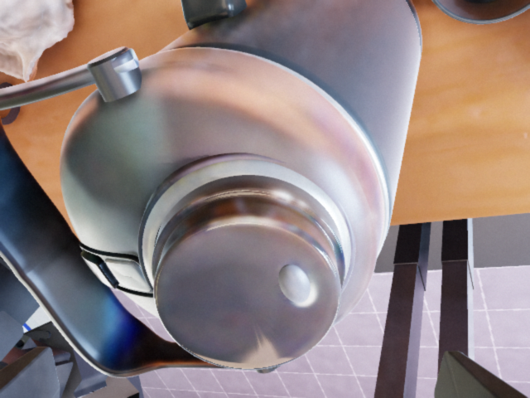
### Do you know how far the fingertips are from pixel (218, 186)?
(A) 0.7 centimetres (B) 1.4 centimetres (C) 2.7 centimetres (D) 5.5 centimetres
D

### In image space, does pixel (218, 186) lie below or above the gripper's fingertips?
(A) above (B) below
A

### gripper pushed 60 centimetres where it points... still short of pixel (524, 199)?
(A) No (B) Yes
A

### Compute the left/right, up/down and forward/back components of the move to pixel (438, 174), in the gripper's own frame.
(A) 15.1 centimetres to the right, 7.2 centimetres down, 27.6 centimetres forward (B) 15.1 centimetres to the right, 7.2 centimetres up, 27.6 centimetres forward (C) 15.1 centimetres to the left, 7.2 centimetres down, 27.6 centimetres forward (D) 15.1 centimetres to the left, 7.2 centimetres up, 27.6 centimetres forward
A

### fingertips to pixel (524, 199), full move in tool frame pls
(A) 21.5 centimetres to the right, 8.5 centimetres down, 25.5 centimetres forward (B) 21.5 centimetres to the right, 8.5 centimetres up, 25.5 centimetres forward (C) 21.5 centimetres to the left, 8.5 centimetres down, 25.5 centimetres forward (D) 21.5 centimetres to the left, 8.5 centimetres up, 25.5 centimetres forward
A

